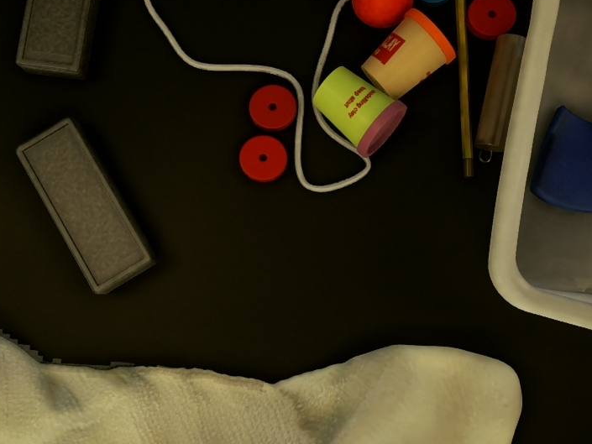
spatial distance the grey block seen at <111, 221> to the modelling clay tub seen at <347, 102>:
19 cm.
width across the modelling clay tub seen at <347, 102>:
5 cm.
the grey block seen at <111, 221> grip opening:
5 cm.
